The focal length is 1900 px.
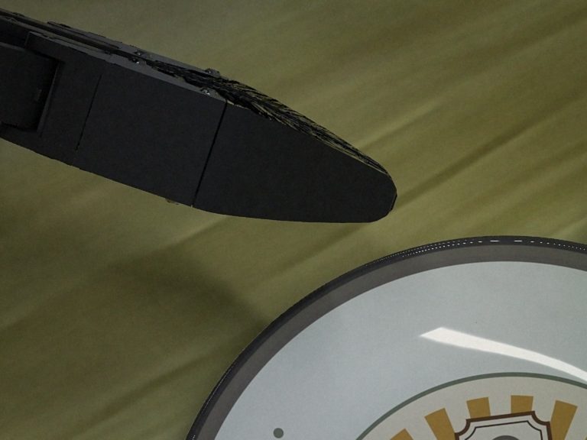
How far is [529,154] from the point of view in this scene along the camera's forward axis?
592 millimetres

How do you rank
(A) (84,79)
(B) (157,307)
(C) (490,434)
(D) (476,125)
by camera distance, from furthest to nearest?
(D) (476,125) → (B) (157,307) → (C) (490,434) → (A) (84,79)

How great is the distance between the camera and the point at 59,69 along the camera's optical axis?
453mm

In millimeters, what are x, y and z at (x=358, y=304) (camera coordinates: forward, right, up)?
(530, 18, -24)

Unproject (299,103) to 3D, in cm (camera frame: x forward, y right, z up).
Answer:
(60.0, 0.2, 3.7)

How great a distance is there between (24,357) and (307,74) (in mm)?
133

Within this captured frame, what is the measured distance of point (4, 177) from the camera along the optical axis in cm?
58.1

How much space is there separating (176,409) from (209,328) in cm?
2.8

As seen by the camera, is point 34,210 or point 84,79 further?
point 34,210

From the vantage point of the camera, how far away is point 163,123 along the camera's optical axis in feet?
1.471

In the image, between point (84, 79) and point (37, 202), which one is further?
point (37, 202)

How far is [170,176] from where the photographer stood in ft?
1.477

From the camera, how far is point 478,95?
23.77 inches

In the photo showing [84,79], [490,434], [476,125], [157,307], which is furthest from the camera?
[476,125]

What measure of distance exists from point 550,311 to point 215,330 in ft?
0.322

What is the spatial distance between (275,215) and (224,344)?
0.100 metres

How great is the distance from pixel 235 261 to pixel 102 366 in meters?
0.052

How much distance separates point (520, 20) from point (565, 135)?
4.8 centimetres

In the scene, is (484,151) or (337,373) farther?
(484,151)

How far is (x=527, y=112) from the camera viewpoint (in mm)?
601

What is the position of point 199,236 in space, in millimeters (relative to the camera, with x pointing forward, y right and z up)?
(571, -28, -5)

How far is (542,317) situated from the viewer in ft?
1.728

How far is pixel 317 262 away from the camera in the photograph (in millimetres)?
567
